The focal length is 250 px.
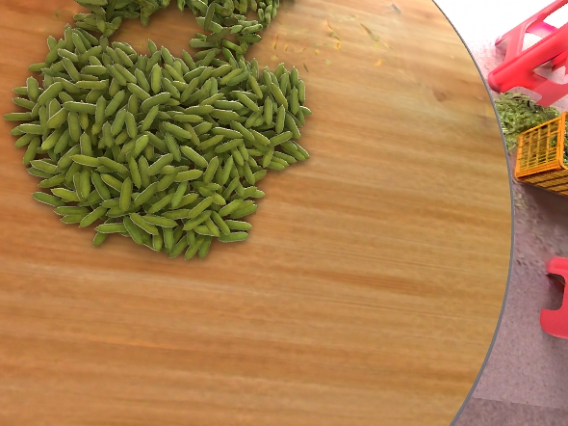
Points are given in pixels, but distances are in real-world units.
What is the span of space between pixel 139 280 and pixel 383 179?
42.3 centimetres

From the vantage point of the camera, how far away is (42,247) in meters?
0.34

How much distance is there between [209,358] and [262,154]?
12.23 inches

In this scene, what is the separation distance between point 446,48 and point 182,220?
1.985 ft

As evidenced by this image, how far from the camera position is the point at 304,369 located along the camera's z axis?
37.2cm

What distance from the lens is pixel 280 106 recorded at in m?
0.40

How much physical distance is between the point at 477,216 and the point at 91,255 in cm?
63.5

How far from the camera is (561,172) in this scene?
4.164 feet

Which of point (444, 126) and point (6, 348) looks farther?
point (444, 126)

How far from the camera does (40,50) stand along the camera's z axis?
378 millimetres

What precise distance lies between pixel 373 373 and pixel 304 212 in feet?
0.87

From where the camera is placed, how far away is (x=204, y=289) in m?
0.36

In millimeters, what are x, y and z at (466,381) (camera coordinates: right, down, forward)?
(287, 265, 410)

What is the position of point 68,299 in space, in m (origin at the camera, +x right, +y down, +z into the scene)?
(-0.299, 0.119, 0.334)

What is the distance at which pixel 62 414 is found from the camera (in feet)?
1.03

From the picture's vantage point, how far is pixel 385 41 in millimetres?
490

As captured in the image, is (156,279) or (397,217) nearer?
(156,279)

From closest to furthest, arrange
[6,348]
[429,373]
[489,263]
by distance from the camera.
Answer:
[6,348]
[429,373]
[489,263]

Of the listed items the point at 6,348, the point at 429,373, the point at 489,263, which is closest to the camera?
the point at 6,348

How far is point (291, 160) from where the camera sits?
41.1 centimetres

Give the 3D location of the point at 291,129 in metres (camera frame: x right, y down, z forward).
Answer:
(0.010, -0.136, 0.402)

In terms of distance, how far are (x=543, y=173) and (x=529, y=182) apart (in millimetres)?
116

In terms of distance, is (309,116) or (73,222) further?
(309,116)
